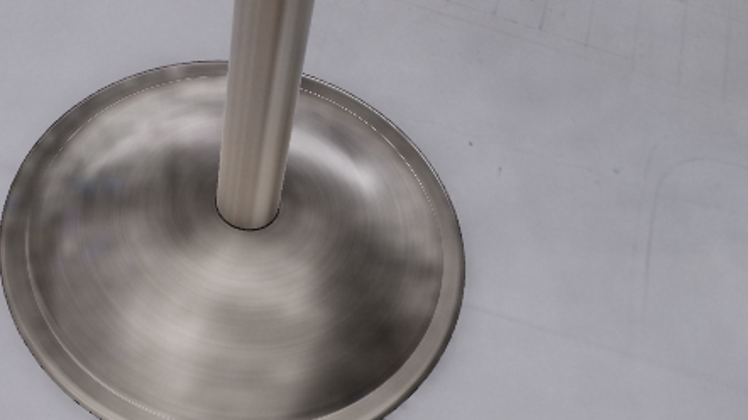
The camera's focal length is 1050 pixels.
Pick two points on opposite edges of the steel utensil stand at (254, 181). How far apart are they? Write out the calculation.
Actual span ≈ 14.2 cm
Edge pixels: (1, 280), (397, 127)
Apparent span = √((397 − 1)² + (280 − 127)²) = 425 px
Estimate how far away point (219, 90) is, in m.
0.356
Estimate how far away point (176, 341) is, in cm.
30.6
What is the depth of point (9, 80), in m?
0.353
